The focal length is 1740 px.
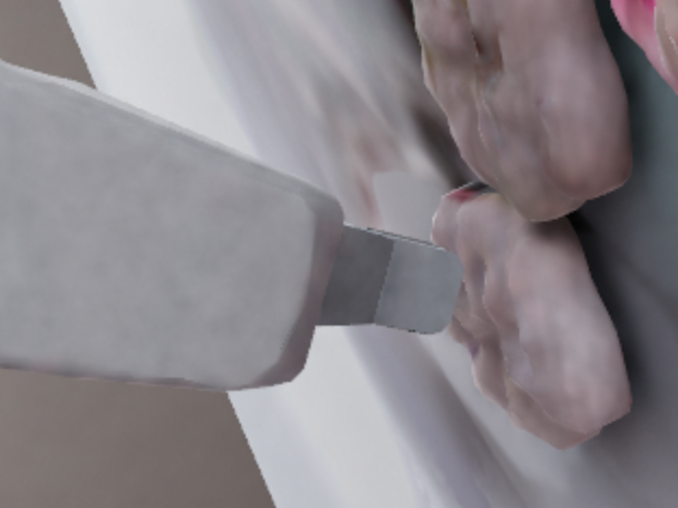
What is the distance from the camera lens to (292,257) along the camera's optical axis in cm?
29.2

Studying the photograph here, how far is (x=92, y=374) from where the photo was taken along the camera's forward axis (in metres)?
0.287

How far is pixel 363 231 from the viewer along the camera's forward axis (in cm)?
34.1

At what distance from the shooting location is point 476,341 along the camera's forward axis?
43.0 centimetres

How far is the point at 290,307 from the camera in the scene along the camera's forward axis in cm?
29.4

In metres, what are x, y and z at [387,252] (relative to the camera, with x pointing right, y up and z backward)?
(0.010, 0.000, -0.350)

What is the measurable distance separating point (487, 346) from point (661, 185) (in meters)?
0.088

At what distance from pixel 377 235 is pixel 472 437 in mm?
188

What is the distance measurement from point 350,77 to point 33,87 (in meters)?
0.213

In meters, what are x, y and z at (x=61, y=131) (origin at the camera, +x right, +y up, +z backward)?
(-0.044, 0.019, -0.279)

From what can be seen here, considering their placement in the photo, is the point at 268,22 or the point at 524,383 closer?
the point at 524,383

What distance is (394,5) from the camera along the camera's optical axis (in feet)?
1.421

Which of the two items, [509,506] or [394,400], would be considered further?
[394,400]

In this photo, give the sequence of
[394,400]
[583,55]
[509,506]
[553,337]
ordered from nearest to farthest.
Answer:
[583,55]
[553,337]
[509,506]
[394,400]

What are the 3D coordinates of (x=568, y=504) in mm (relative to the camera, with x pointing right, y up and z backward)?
(62, -68, -469)

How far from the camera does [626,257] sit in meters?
0.373

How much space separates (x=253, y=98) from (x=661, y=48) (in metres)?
0.299

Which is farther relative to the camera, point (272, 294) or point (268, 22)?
point (268, 22)

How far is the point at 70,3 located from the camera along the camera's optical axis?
0.848 metres

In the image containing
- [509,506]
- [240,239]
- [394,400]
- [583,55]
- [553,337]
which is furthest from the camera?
[394,400]

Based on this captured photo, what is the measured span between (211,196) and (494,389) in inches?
6.27

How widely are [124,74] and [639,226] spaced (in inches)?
18.15

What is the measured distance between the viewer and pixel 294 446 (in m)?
0.785
